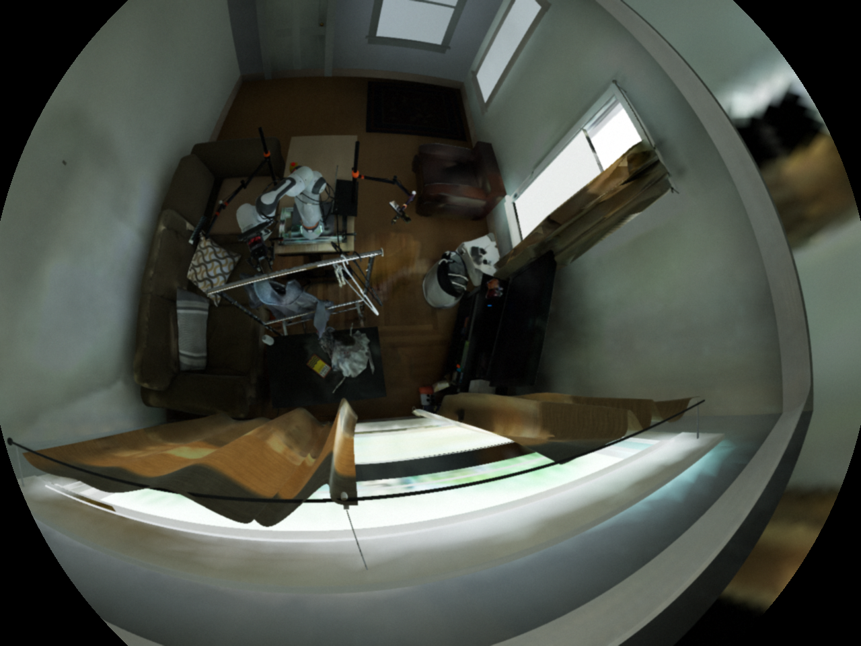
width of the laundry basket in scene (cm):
53
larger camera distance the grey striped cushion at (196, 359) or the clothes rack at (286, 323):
clothes rack
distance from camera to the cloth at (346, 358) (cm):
219
